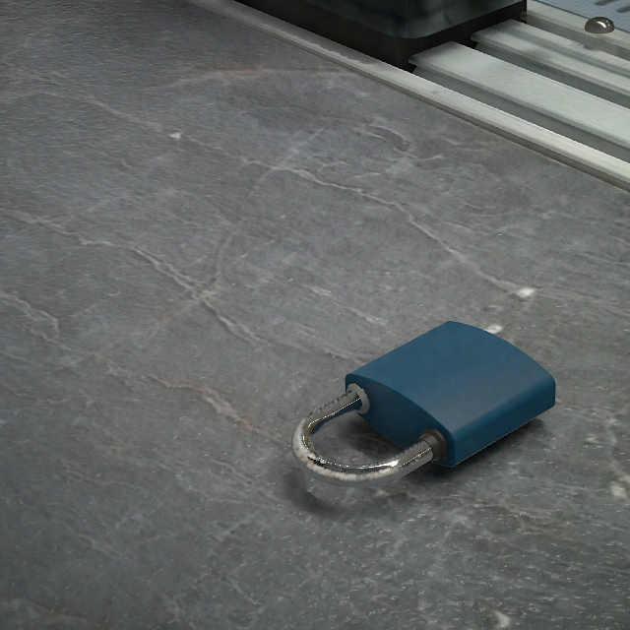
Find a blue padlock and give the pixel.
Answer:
(459, 407)

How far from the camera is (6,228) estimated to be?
1.679 feet

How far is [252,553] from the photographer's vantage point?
0.372 metres

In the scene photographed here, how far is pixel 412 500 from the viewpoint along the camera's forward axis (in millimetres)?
386

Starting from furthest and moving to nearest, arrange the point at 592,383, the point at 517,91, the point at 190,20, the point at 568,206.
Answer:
the point at 190,20, the point at 517,91, the point at 568,206, the point at 592,383

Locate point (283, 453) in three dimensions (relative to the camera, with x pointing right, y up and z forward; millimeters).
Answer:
(-8, -33, 404)

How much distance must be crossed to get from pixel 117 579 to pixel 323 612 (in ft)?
0.151

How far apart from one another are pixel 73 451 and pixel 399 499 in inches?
3.17

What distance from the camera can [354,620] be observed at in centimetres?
35.2

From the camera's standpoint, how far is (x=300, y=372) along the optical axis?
435mm

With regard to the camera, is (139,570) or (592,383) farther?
(592,383)

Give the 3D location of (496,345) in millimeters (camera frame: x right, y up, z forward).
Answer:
(43, -7, 410)

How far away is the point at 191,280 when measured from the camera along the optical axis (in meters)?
0.479

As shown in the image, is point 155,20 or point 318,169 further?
point 155,20

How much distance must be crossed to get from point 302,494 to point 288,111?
215 millimetres

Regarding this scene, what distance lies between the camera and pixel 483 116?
558 millimetres

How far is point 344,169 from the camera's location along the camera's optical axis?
0.535 meters

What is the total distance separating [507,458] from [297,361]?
6.7 centimetres
